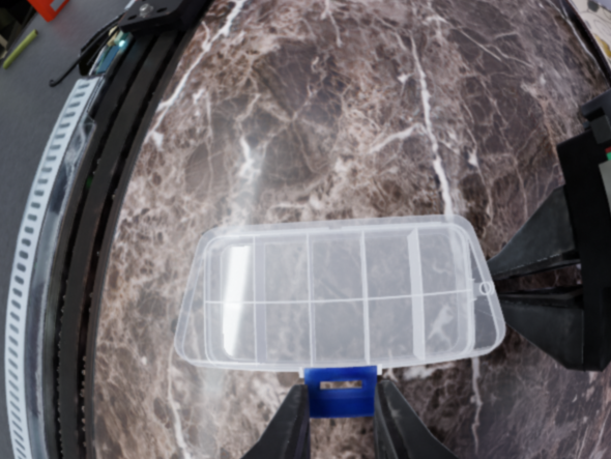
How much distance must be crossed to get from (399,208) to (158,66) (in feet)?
0.717

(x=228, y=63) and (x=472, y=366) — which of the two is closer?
(x=472, y=366)

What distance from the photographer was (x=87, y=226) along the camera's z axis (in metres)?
0.174

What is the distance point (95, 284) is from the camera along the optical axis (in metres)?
0.164

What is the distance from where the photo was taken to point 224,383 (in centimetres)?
14.3

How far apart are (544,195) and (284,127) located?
0.173 m

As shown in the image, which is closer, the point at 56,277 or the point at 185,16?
the point at 56,277

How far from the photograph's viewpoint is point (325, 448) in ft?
0.424

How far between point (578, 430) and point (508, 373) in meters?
0.090

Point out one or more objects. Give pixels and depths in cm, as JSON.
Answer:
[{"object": "yellow-green rod", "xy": [32, 35], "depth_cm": 26.9}, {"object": "clear plastic pill organizer box", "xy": [378, 313], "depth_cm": 10.3}]

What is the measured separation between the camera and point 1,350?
6.17 inches

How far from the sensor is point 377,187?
0.526 ft

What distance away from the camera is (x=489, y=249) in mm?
145

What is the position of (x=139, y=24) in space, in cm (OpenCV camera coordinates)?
(-14.8, -18.1, 19.3)

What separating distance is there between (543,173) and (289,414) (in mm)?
201

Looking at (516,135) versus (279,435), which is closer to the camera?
(279,435)

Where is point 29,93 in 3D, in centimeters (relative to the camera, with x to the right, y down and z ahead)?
(-34.2, -16.8, 23.1)

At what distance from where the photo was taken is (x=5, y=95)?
24.7 cm
